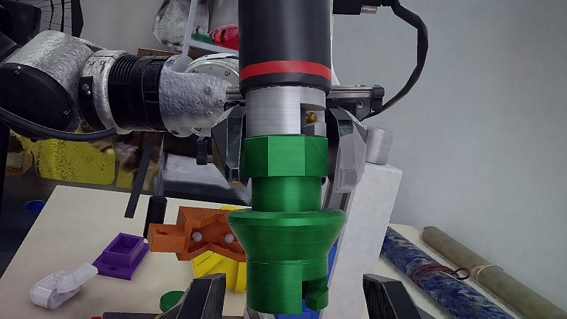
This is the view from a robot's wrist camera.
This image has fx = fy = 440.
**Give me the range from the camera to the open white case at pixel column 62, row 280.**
0.447 m

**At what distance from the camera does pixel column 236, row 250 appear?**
0.370 m

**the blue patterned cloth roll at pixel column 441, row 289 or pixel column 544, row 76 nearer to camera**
The blue patterned cloth roll at pixel column 441, row 289

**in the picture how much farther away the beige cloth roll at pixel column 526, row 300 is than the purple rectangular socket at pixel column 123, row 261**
0.137 m

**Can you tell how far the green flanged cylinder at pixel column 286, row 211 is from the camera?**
0.150 m

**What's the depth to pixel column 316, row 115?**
0.164 m

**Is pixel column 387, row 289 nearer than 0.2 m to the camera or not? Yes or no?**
Yes

